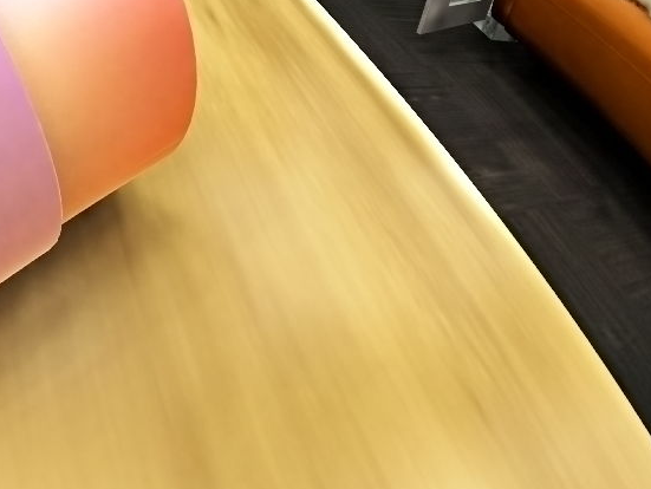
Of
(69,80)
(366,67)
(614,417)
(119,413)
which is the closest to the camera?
(69,80)

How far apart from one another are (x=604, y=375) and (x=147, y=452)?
0.333 ft

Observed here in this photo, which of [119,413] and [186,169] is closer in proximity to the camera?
[119,413]

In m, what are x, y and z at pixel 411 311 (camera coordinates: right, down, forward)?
(0.019, 0.014, 0.128)

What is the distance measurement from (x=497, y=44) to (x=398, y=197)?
2.11 metres

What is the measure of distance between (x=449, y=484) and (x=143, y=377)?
0.194 feet

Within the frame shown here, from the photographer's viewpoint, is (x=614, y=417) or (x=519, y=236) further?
(x=519, y=236)

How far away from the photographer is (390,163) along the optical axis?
6.40 inches

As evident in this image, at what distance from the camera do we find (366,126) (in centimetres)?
17.2

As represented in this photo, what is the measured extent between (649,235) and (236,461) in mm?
1619

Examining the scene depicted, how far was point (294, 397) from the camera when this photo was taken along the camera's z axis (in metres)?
0.11

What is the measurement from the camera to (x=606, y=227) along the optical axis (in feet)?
4.66

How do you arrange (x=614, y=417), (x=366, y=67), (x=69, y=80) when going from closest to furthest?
(x=69, y=80)
(x=614, y=417)
(x=366, y=67)

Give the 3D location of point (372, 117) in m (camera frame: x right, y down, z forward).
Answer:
(0.014, -0.038, 0.177)

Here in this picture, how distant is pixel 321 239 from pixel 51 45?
3.09 inches

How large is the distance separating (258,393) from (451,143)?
1.46 metres

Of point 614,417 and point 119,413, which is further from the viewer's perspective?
point 614,417

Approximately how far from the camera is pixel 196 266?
12.3cm

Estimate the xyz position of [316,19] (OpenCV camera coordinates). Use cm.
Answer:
(-0.3, -8.5, 21.6)

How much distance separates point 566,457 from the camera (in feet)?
0.36

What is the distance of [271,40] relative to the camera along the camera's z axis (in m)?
0.20

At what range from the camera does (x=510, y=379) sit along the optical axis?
0.398 ft

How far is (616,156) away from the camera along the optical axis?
1.69 meters
